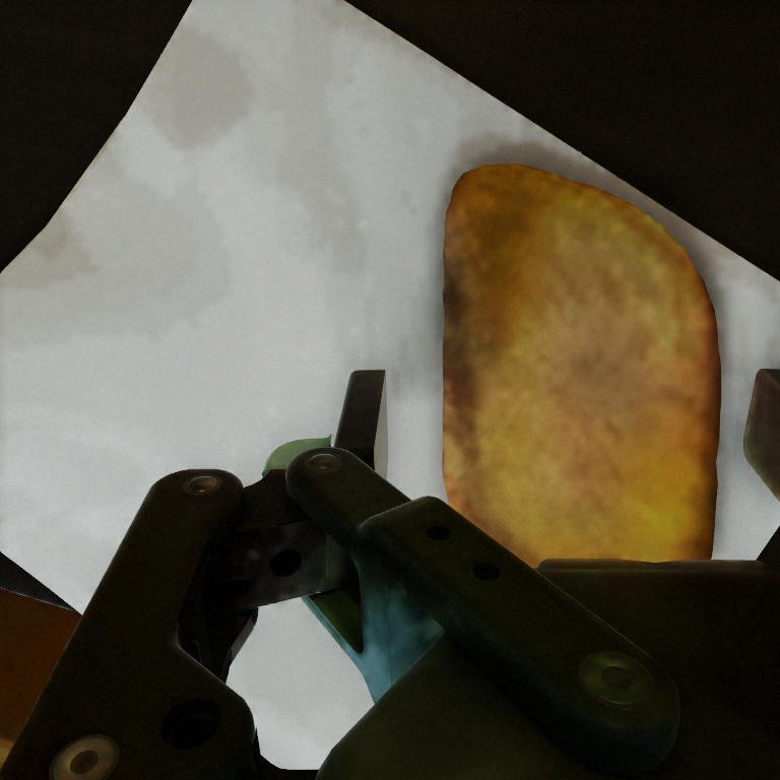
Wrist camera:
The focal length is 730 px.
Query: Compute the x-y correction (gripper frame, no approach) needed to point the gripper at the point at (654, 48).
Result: 2.1 centimeters to the right, 7.1 centimeters up
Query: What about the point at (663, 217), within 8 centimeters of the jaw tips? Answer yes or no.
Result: Yes
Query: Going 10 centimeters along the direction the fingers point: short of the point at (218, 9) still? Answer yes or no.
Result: No
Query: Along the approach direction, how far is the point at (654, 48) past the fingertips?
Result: 3.6 centimeters
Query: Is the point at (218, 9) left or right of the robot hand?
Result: Left
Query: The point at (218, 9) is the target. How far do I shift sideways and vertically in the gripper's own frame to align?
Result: 8.2 centimeters to the left, 8.0 centimeters up
